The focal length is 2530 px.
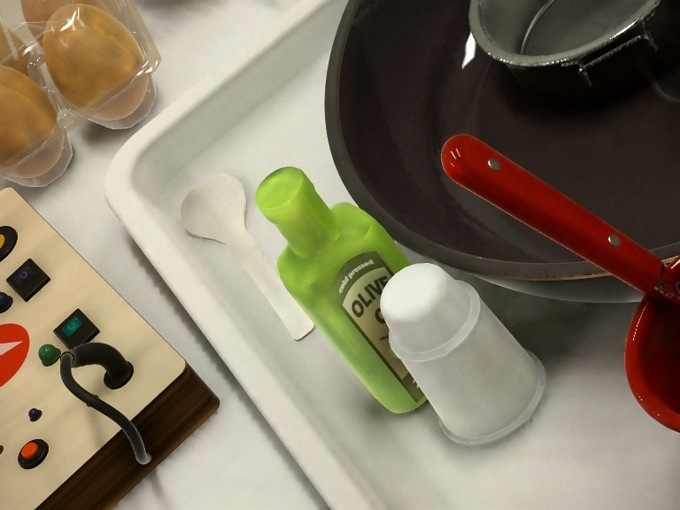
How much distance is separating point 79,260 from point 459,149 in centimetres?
33.9

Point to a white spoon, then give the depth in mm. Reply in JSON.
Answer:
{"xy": [221, 219], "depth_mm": 1137}

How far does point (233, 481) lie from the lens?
1036 millimetres

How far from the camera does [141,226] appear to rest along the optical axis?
1.12 metres

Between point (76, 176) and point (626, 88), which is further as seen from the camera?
point (76, 176)

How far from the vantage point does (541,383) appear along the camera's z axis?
0.97 metres

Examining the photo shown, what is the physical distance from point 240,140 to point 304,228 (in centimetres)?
23.5

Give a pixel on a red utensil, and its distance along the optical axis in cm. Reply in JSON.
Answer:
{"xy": [575, 235], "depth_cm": 84.6}

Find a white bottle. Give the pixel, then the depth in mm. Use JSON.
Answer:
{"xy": [464, 354], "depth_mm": 941}

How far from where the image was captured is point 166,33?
1.27 m

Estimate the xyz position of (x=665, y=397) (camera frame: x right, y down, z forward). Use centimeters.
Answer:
(11.0, 4.8, 85.7)

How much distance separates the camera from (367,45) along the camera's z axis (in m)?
1.09

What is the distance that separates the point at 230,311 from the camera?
41.99 inches

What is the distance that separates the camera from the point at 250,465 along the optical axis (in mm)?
1037

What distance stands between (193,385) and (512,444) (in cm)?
15.7

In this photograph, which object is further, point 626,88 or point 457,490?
point 626,88

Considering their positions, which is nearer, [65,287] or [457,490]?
[457,490]

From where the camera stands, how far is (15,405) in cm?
109.1

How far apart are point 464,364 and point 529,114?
168mm

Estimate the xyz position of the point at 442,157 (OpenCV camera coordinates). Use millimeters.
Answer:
(34, -32, 838)
